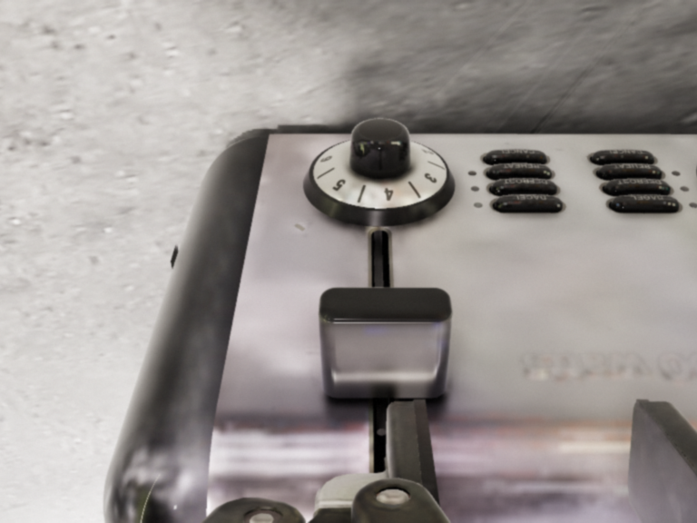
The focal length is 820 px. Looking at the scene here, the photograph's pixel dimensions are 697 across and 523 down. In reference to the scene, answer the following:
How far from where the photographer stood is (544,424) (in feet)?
0.657

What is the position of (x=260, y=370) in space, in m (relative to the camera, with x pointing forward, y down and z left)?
(0.216, 0.029, 0.023)

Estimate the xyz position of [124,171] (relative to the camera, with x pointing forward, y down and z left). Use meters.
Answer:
(0.343, -0.037, 0.093)

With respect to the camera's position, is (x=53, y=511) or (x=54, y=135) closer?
(x=54, y=135)

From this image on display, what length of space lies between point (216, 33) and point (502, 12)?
105 mm

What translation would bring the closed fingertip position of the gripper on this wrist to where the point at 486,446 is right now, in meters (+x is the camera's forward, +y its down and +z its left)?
(0.032, 0.008, 0.002)

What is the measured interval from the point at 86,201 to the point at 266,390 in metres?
0.178

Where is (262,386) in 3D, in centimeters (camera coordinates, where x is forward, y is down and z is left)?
(21.2, 3.2, 2.2)

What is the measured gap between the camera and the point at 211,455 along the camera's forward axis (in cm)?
19.8

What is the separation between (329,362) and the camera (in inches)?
7.82

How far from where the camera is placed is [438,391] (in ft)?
0.670

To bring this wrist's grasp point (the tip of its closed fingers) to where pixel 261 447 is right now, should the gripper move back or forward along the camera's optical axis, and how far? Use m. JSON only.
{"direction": "forward", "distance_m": 0.033}

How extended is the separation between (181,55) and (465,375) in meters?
0.173

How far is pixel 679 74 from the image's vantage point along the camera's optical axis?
1.020 feet

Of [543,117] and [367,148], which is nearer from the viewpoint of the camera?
[367,148]

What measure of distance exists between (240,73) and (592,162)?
0.136 meters

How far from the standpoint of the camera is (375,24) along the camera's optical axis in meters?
0.302

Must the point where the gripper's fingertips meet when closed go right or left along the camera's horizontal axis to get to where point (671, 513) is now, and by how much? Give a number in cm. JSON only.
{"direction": "right", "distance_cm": 2.0}

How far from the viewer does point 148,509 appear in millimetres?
197

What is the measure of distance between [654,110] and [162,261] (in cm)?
21.9

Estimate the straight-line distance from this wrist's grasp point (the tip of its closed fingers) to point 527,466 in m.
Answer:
0.032

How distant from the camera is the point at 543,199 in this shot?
10.70 inches

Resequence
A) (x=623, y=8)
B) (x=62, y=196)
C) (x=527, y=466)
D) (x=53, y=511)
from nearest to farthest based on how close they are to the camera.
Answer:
(x=527, y=466) → (x=623, y=8) → (x=62, y=196) → (x=53, y=511)

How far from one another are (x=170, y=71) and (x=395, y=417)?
206 mm

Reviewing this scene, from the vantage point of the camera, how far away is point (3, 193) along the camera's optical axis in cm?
35.1

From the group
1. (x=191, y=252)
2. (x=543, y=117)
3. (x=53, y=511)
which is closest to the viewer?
(x=191, y=252)

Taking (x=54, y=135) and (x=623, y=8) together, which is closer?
(x=623, y=8)
